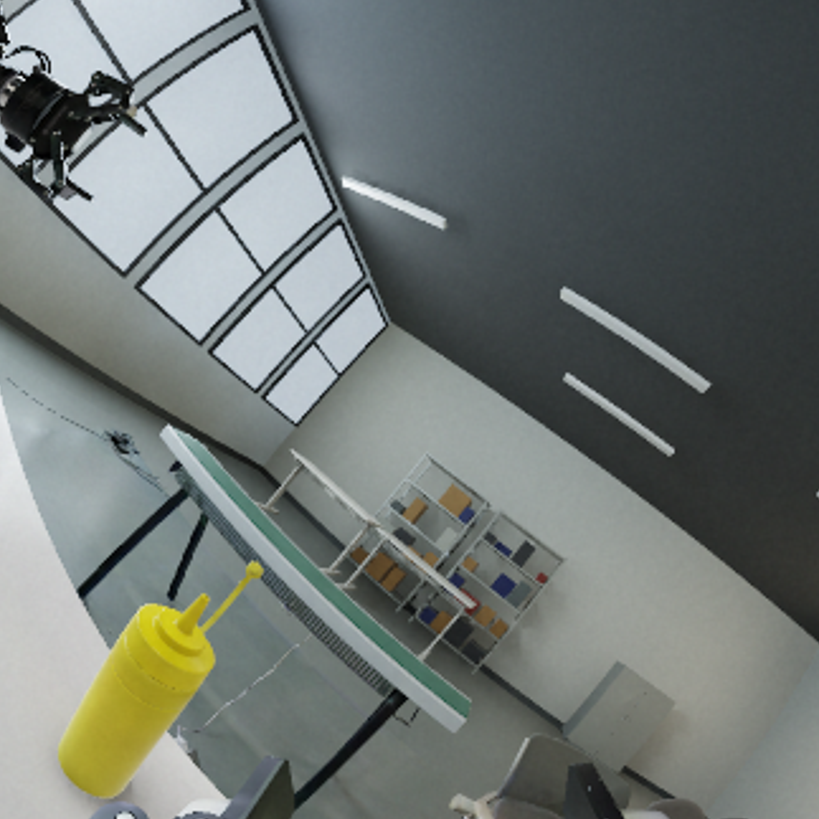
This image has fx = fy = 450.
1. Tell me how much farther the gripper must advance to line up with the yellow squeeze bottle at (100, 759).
79 millimetres
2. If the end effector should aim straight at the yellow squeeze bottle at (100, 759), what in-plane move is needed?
Left by 230 millimetres and down by 95 millimetres
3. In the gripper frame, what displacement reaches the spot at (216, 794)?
Left by 208 millimetres, down by 190 millimetres and forward by 194 millimetres
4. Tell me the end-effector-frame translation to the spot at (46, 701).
Left by 325 millimetres, down by 87 millimetres and forward by 114 millimetres
